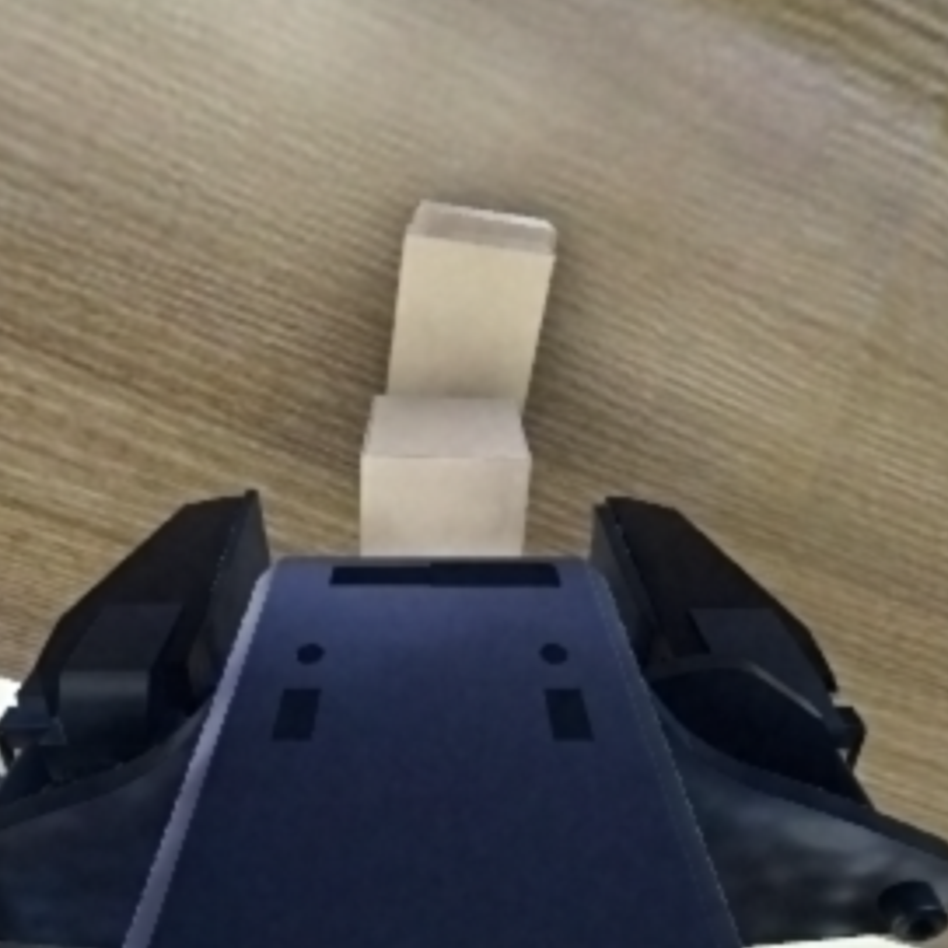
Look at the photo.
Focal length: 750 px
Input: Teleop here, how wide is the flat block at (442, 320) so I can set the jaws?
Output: Around 2.9 centimetres.
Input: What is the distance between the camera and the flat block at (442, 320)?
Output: Around 14.9 centimetres.
